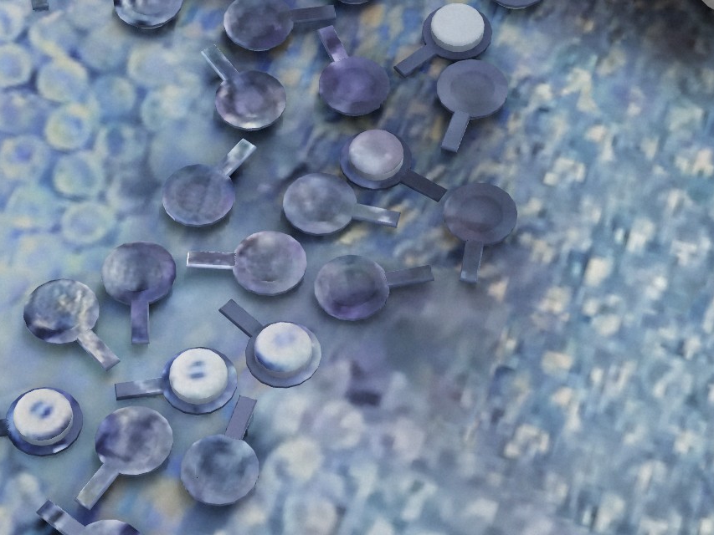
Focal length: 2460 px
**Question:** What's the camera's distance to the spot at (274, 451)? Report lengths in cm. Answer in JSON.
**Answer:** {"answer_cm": 49.2}

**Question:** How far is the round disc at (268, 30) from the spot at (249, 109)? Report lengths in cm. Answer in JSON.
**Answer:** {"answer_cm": 2.2}

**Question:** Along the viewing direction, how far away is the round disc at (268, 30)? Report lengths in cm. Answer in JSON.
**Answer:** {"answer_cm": 54.5}

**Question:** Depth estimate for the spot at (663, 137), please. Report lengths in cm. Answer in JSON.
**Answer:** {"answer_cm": 53.4}

